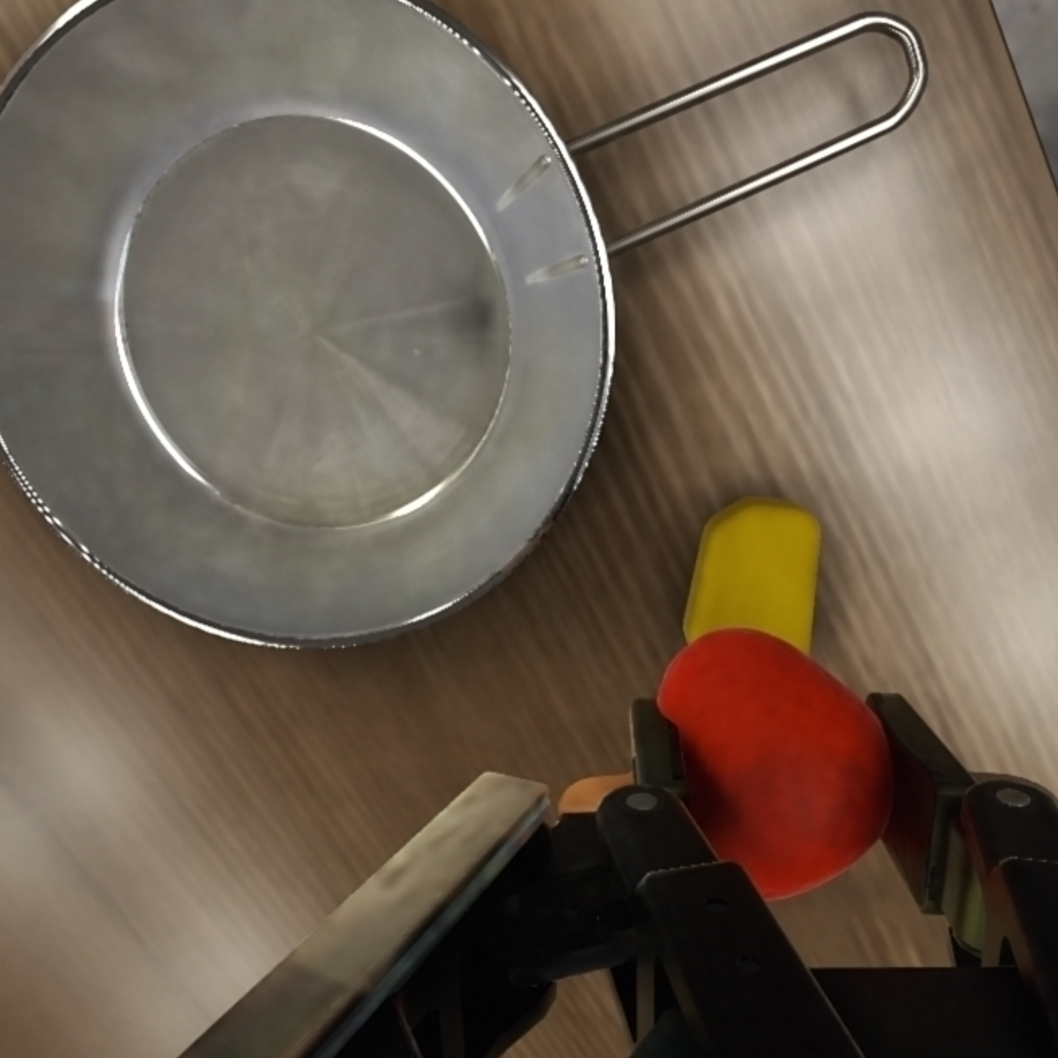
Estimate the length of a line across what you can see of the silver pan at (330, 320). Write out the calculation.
Actual size ≈ 12.6 cm
Opposite edges: (389, 639), (453, 16)
Size in pixels = √((453 − 389)² + (639 − 16)²) = 626 px
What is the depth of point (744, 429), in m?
0.214
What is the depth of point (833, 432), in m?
0.214
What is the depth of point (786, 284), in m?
0.205
